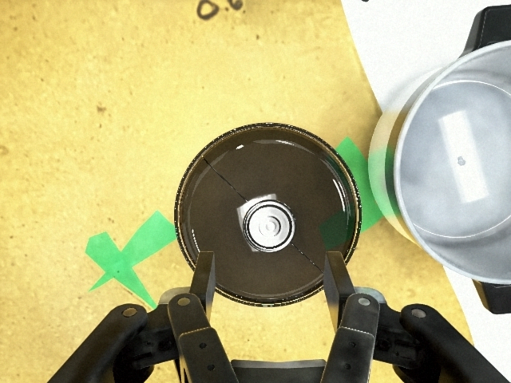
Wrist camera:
Which way, and how far, should the hand shift sideways to be centered on the point at (231, 73) in mm?
left by 23
Please check if the fingers are aligned to the dark pot lid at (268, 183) within 10 millimetres.
No.
Which way is the point at (78, 295), left or right of the gripper jaws?
left
Work out how far the gripper fingertips are from the point at (53, 362). Measure in mm. Leave out the unit.
189
In the wrist cam view, is the point at (231, 73) up or down from where the gripper points, and by how much in mm?
up by 87
